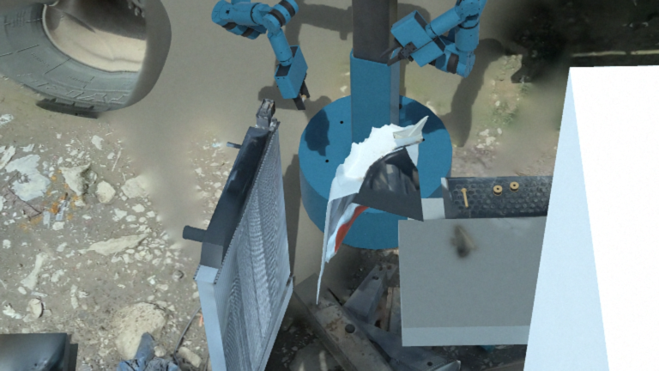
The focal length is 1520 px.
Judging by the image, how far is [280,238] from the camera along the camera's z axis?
16.841 ft

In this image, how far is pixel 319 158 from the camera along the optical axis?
18.029 ft

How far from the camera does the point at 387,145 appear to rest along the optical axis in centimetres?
438.3

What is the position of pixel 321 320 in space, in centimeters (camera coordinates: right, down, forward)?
(-2.8, 46.8, 528.2)

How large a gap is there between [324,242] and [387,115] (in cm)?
96.4

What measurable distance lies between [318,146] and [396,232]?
423 millimetres

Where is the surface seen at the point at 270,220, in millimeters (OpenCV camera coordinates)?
(-190, 113, 4936)

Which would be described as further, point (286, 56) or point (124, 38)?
point (124, 38)

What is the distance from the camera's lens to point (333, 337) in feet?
17.20

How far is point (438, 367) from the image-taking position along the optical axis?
5.21 m

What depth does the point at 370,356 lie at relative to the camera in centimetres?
519.3

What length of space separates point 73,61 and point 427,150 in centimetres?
137.5

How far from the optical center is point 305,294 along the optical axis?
17.523ft

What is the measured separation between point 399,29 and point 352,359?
1401mm

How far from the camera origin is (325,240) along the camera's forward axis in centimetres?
439.3

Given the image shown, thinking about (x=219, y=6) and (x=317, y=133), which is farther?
(x=317, y=133)

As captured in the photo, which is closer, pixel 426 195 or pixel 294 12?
pixel 294 12

